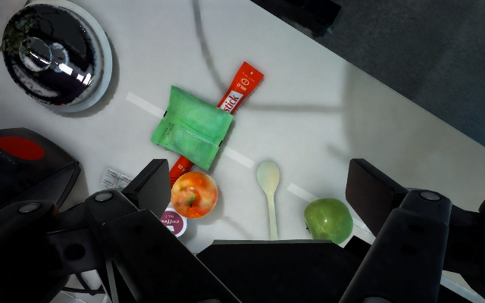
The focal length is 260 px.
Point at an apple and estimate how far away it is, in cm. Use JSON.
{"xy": [192, 204], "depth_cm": 36.9}
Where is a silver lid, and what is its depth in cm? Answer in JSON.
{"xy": [58, 69], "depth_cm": 35.0}
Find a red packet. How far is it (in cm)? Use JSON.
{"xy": [249, 79], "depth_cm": 37.4}
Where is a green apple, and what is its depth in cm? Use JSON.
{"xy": [333, 225], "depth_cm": 35.4}
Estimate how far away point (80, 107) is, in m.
0.383
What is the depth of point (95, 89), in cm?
37.2
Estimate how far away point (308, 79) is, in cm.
37.6
